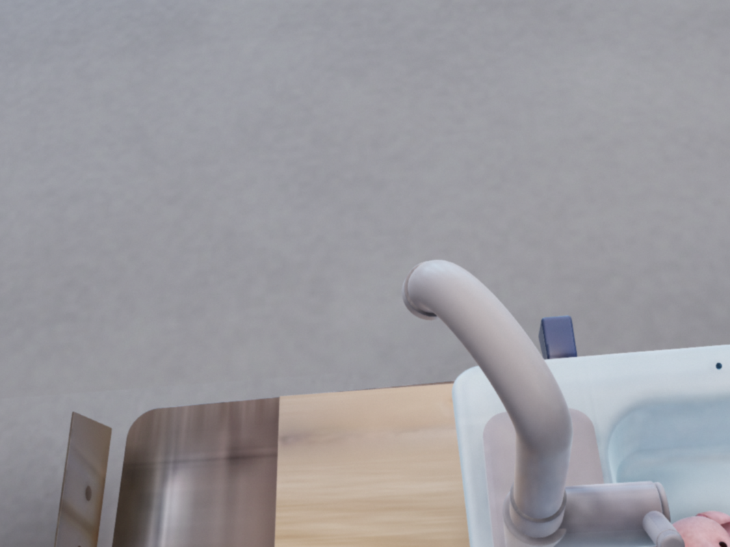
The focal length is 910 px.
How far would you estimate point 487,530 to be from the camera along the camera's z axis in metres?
0.421

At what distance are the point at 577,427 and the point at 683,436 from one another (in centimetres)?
7.7

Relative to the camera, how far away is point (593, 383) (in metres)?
0.455

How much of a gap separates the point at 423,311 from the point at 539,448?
0.067 m

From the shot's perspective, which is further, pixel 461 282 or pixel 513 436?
pixel 513 436

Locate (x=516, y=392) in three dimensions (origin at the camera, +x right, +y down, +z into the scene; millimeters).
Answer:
(48, 38, 291)

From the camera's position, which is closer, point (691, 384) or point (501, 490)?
point (501, 490)

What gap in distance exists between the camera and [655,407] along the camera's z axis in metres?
0.452

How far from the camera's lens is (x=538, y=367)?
292 mm

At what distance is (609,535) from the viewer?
36.7cm

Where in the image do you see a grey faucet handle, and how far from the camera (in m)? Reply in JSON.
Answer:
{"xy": [655, 523], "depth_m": 0.351}

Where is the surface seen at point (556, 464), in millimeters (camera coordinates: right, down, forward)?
(65, 65, 308)

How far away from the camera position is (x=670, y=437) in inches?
18.68

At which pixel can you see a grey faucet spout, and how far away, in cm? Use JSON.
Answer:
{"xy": [516, 377], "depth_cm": 29.0}

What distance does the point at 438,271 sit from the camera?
0.317 m

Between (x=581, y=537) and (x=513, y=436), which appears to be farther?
(x=513, y=436)

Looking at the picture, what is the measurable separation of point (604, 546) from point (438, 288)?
0.141 m

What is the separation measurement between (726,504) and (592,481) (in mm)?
99

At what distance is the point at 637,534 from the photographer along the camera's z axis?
0.366 meters
